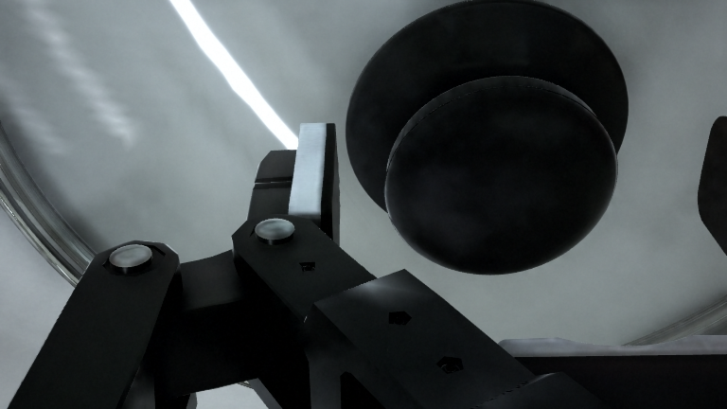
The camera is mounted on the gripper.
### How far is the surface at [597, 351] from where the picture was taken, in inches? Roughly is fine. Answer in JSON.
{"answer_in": 4}

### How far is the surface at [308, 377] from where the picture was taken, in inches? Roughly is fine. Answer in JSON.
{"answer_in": 5}

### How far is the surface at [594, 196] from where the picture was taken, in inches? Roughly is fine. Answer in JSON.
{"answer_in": 6}

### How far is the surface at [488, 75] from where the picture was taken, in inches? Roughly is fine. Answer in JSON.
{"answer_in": 6}

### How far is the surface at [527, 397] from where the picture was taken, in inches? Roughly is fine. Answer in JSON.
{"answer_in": 3}

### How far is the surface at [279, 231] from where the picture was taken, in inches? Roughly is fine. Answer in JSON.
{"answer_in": 4}

